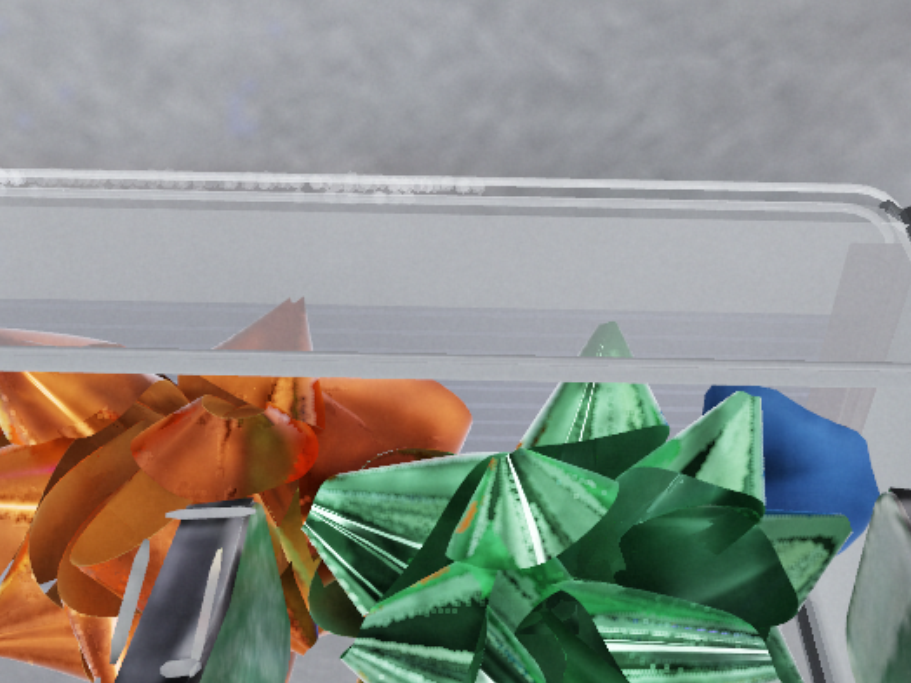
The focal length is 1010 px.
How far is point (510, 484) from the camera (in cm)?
10.4
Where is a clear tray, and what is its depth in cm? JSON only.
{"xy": [259, 305], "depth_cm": 10.8}
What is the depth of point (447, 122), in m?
0.121
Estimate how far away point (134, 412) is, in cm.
13.1
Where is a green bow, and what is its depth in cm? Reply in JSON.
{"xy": [585, 588], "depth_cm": 12.0}
